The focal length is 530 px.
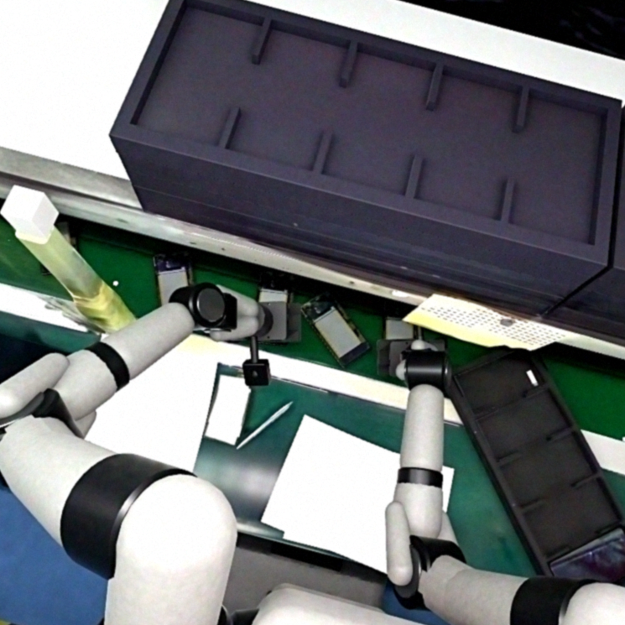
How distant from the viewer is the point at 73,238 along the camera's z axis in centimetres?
112.3

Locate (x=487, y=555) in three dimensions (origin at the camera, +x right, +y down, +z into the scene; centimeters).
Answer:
(32.6, 45.2, 93.2)

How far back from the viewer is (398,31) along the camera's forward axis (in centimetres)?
76.9

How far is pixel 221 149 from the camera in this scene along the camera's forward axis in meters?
0.519

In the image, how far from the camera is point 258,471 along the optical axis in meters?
0.966

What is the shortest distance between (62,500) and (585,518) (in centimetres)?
93.5

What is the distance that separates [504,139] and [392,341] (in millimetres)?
470

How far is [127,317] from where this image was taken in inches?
39.02

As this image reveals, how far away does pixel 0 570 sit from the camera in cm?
152.4

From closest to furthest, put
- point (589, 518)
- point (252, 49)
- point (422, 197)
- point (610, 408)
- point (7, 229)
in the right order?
point (422, 197)
point (252, 49)
point (589, 518)
point (610, 408)
point (7, 229)

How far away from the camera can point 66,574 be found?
60.20 inches

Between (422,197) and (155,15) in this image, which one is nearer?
(422,197)

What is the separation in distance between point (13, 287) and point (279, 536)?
0.714 metres

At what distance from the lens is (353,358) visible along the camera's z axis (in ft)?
3.486

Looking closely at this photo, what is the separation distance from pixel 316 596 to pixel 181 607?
0.478 ft

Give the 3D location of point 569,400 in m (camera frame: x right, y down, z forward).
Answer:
(0.534, 0.184, 1.065)

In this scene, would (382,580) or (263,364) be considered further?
(382,580)
